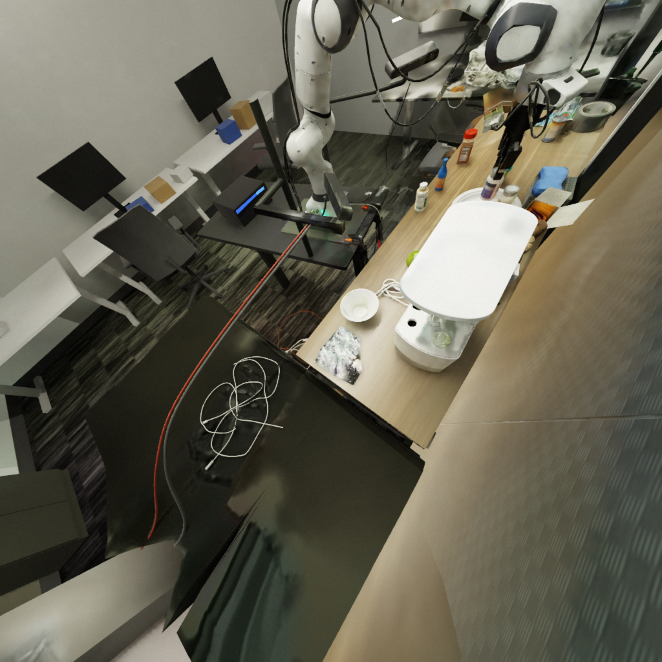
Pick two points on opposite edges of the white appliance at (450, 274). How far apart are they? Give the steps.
Physical size ≈ 15.1 cm
Endpoints: (418, 253), (496, 305)
Size in the image = √((496 - 418)² + (305 - 253)²) = 94 px
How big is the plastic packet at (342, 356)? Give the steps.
Physical size ≈ 14.3 cm
Endpoints: (331, 374), (356, 336)
Size in the image = √((356 - 331)² + (374 - 336)²) = 45 px
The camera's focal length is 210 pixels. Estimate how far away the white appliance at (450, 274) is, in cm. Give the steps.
Depth = focal length · physical size / size in the image = 210 · 15.1 / 94 = 33.7 cm
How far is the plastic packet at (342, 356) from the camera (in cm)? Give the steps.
Depth = focal length · physical size / size in the image = 210 · 14.3 / 45 = 66.7 cm
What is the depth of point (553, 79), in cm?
44.4
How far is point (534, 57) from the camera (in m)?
0.429
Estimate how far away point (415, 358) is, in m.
0.526
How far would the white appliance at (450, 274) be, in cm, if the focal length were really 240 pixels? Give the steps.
Depth = focal length · physical size / size in the image = 240 · 15.1 / 94 = 38.6 cm
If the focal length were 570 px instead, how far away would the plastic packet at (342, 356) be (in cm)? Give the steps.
Depth = focal length · physical size / size in the image = 570 · 14.3 / 45 = 181.1 cm
